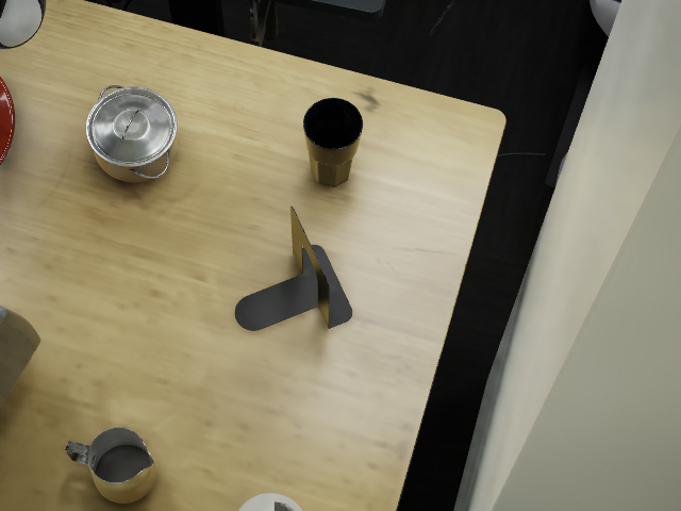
Could you tell me how far apart the silver pot lid at pixel <119, 132> and the black plastic cup at pixel <342, 128> really are?
Answer:
1.0 ft
distance camera the spot at <25, 220>
Answer:
6.6 ft
What's the camera's distance to the silver pot lid at pixel <119, 132>?
Answer:
6.5 ft
In terms of distance from the camera, does the spot at <566, 87> exceed the black metal bookend at pixel <276, 305>?
Answer:
Yes
Please report the distance between the lens and the black plastic cup at pixel <342, 128>.
Answer:
6.5 ft
For the log: distance between the metal pitcher at pixel <111, 451> and the black metal bookend at pixel <276, 305>?
Answer:
0.9 ft
If I drew a straight line from the spot at <110, 252> to the spot at <566, 87>, how long would it be?
Answer:
4.0 ft
Estimate depth: the metal pitcher at pixel <111, 451>.
Answer:
6.1 ft
